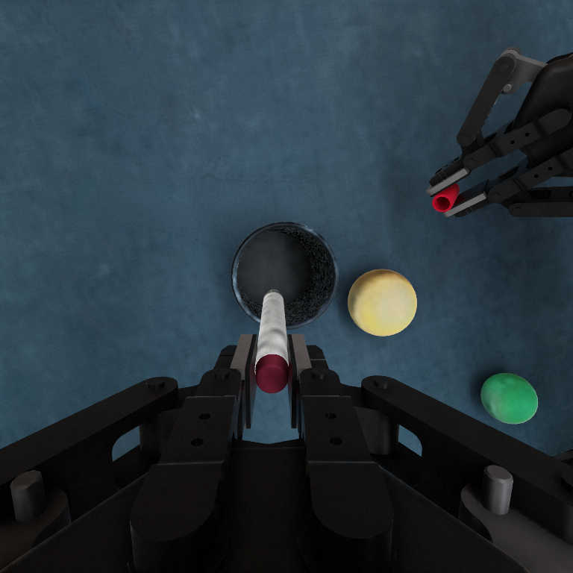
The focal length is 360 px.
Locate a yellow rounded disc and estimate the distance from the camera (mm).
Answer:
(386, 310), 323 mm

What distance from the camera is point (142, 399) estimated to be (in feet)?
0.318

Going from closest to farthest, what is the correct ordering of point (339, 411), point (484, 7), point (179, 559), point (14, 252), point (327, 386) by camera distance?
point (179, 559) → point (339, 411) → point (327, 386) → point (14, 252) → point (484, 7)

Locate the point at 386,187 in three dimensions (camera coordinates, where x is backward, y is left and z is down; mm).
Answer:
(-377, -104, -103)

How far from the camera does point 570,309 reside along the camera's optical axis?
421 millimetres

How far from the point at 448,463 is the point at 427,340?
0.341 m

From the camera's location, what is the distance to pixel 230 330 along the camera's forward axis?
14.62 inches

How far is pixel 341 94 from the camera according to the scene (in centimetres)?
36.1

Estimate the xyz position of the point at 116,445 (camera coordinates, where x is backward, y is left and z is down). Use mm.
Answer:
(-368, 174, 162)

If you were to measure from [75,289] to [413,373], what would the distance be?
1.190 feet

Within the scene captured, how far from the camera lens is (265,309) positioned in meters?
0.208

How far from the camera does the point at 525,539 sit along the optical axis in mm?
65

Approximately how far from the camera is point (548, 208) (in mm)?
262

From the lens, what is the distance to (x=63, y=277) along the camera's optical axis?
345 mm

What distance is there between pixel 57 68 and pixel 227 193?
0.184m

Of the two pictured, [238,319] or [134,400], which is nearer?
[134,400]

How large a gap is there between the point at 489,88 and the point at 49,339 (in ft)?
1.382

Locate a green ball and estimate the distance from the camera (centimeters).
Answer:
[501,394], 37.5 centimeters

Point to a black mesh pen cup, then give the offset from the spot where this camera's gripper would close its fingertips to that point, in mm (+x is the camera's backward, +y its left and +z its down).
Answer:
(257, 257), offset (-215, 23, -61)

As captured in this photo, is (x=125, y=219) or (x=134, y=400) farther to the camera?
(x=125, y=219)
